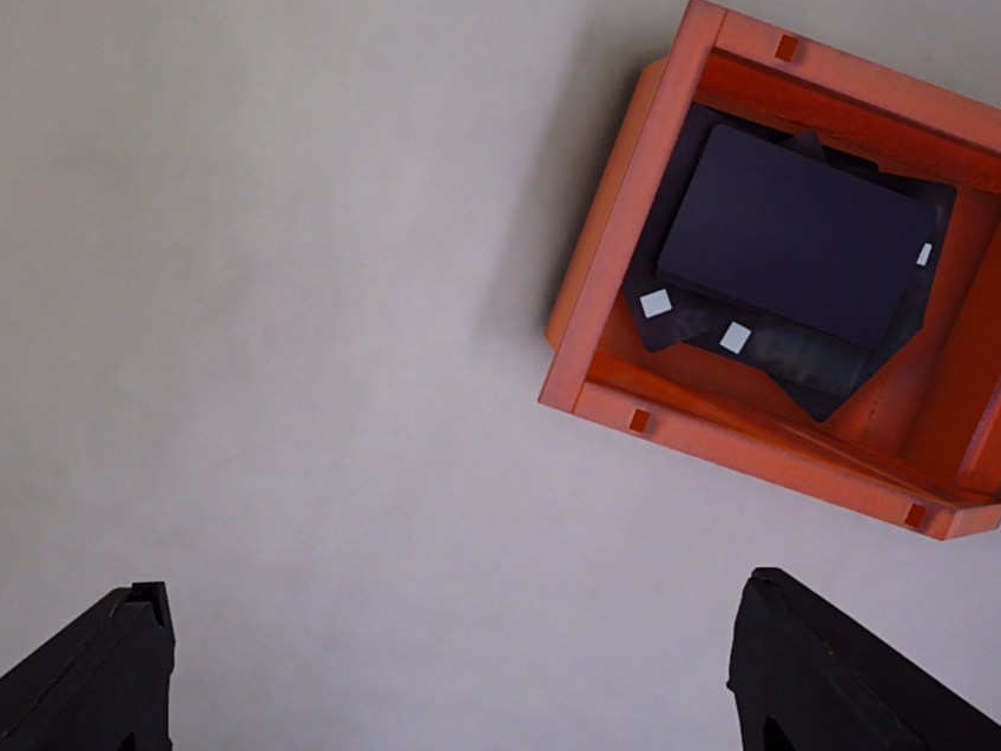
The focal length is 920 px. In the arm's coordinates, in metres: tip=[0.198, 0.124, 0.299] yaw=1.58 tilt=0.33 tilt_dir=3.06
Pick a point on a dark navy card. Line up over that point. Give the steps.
Dark navy card: at (732, 217)
Where the gripper would land: (426, 289)
Offset right in the picture ≈ 0.107 m
Offset up in the picture ≈ 0.025 m
Picture right, in the arm's axes = (cos(yaw), sin(yaw)) = (cos(1.58), sin(1.58)) = (-0.009, 1.000)
Picture up, in the arm's axes = (-sin(yaw), cos(yaw)) = (-1.000, -0.009)
Move = offset right * picture right + offset up * picture up = 0.107 * (-0.009, 1.000) + 0.025 * (-1.000, -0.009) = (-0.026, 0.107) m
Target = tip + move = (0.198, 0.124) + (-0.026, 0.107) = (0.172, 0.231) m
Length of the move = sqrt((-0.026)^2 + 0.107^2) = 0.110 m
Lined up to begin with (within 0.02 m)? 0.110 >= 0.02, so no
